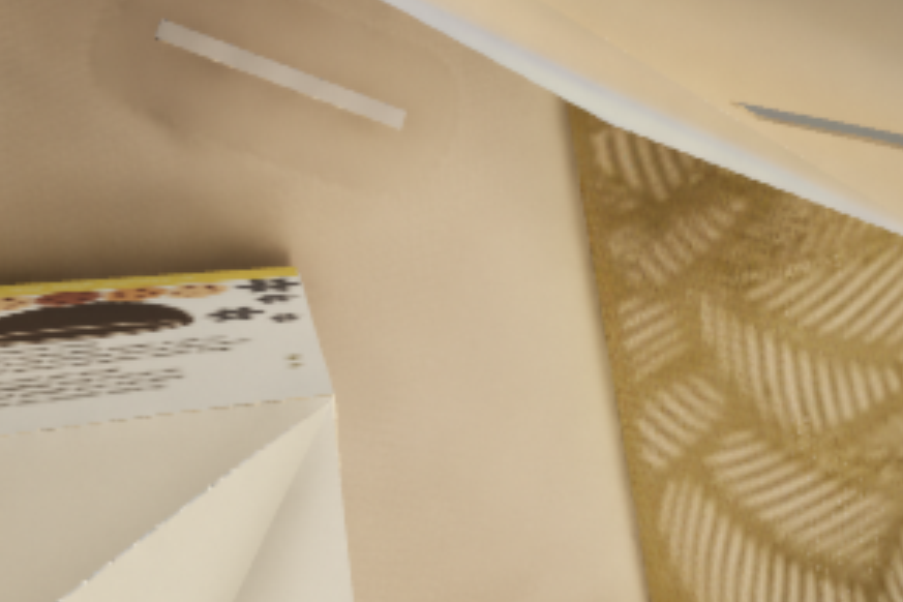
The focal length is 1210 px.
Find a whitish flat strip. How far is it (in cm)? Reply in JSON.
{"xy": [162, 32], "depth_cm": 27.5}
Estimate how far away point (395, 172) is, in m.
0.297
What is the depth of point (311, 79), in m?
0.286
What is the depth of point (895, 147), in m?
0.113
